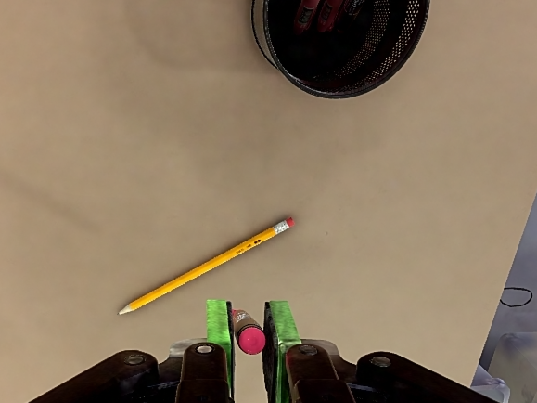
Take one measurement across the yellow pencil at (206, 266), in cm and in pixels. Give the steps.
Real size ≈ 18.1 cm
Opposite edges: (118, 314), (292, 220)
Size in the image = √((292 − 118)² + (314 − 220)²) = 198 px
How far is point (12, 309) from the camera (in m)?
0.426
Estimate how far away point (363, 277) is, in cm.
41.3
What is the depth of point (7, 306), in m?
0.425
